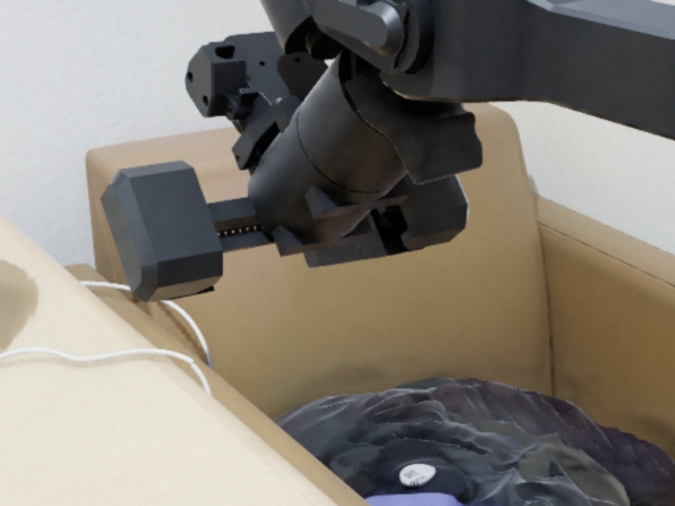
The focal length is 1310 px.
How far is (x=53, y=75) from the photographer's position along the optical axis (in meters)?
1.596

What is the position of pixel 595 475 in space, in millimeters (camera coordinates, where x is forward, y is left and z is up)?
(1497, -295, -254)

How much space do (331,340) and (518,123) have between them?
0.522 m

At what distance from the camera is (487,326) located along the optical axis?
1726mm

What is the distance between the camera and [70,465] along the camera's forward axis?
1.027 metres

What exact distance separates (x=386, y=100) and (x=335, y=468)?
913 millimetres

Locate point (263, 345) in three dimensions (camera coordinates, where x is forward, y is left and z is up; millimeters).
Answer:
(1539, 88, -109)

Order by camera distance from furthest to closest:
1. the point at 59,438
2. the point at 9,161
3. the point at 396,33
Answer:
1. the point at 9,161
2. the point at 59,438
3. the point at 396,33

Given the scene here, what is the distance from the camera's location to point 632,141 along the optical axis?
5.675 ft

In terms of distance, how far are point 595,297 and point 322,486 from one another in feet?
2.257

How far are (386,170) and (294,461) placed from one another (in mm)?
659

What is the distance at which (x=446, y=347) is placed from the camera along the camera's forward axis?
1691 mm

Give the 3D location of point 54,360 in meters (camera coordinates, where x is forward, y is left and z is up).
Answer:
(1.192, 0.258, -0.098)

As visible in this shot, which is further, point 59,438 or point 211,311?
point 211,311

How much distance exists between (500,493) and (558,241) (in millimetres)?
531

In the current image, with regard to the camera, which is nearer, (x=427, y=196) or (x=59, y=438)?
(x=427, y=196)

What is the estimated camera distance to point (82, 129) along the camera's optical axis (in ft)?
5.386

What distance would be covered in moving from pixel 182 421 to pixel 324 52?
0.574m

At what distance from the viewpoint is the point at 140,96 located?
1671 mm

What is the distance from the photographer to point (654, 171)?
170.5 centimetres

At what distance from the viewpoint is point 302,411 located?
4.989ft

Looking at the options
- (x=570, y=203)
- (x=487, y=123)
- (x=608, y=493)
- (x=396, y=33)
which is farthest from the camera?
(x=570, y=203)

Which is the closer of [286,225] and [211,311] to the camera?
[286,225]
